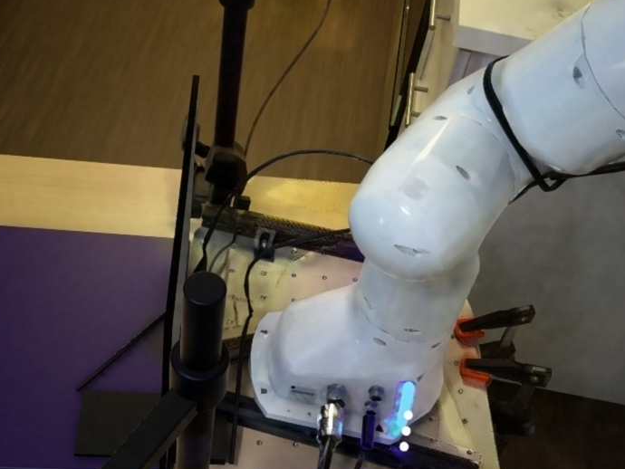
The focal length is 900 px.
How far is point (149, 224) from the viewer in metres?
1.20

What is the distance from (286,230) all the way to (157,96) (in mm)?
1368

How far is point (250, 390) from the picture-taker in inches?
40.86

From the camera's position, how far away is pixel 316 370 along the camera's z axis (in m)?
0.94

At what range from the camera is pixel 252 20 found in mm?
2703

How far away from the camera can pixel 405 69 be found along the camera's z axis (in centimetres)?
200.9

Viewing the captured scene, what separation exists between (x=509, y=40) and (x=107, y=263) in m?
0.65

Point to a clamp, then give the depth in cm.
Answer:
[489, 350], 119.3 cm

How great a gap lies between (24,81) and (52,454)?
166.1 centimetres

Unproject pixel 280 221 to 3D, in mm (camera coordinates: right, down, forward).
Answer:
(-42, -17, 1181)

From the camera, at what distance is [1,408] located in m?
0.97

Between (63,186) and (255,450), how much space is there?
46.8 centimetres

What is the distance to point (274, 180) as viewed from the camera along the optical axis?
128.2cm

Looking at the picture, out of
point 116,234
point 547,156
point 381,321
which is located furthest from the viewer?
point 116,234

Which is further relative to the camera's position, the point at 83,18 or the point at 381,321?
the point at 83,18

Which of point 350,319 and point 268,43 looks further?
point 268,43

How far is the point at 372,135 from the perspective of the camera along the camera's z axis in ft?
8.06

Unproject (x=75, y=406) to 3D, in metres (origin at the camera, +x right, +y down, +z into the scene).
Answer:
(-0.259, 0.188, 0.985)
